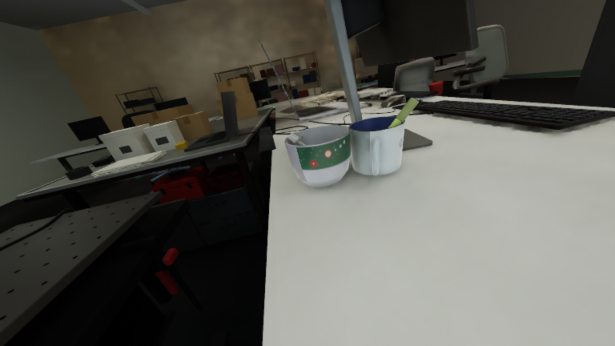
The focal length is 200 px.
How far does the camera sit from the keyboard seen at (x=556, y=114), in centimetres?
44.4
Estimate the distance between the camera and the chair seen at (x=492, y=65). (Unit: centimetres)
115.7
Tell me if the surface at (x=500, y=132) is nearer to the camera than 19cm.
no
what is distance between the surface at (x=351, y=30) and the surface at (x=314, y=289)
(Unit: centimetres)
51.5
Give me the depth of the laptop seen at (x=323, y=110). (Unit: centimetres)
116.1
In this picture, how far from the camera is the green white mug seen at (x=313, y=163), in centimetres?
35.5
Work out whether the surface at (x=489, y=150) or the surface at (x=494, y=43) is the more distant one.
surface at (x=494, y=43)
